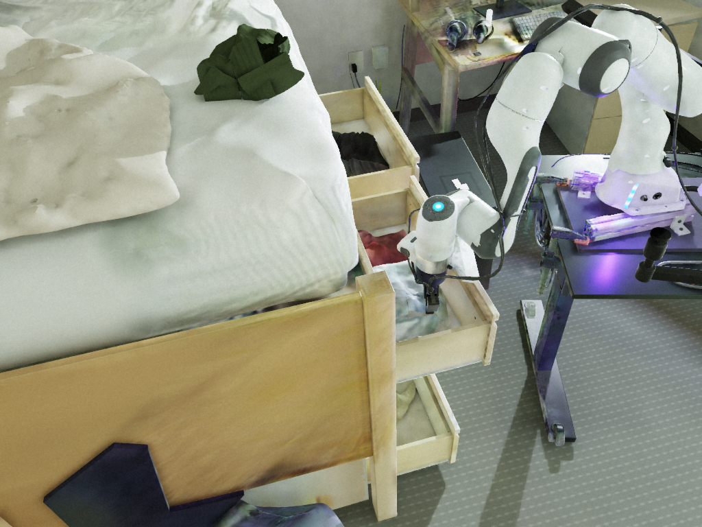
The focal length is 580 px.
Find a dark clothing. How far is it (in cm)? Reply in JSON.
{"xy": [262, 75], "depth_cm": 125.9}
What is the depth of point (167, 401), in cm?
115.0
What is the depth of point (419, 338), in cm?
140.1
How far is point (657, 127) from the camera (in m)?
1.393
